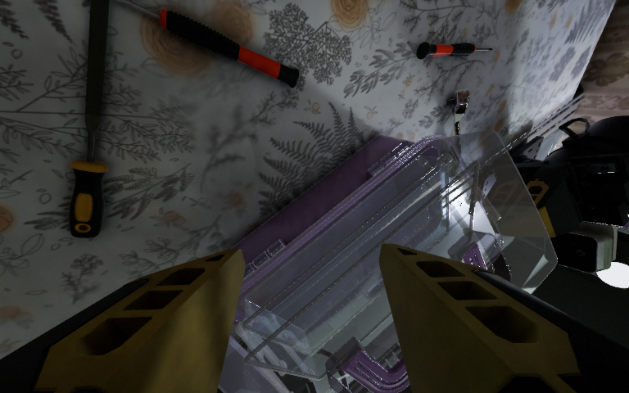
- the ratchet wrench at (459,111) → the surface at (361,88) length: 16.2 centimeters
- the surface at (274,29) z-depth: 15.9 centimeters
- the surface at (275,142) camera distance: 19.8 centimeters
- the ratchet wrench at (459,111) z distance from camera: 27.6 centimeters
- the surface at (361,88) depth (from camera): 21.5 centimeters
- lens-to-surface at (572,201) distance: 20.0 centimeters
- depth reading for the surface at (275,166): 21.0 centimeters
